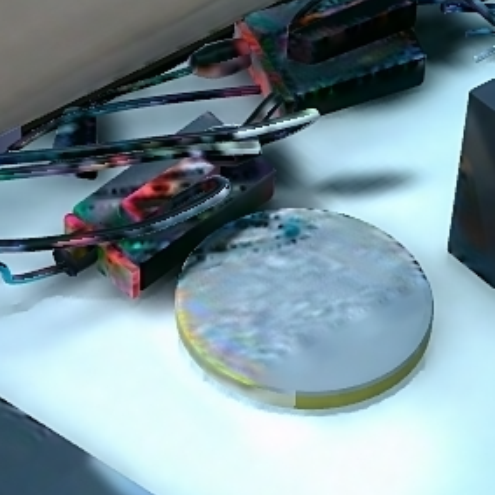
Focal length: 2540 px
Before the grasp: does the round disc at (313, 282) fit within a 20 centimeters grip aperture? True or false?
true
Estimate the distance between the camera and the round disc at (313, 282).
About 112.6 centimeters.
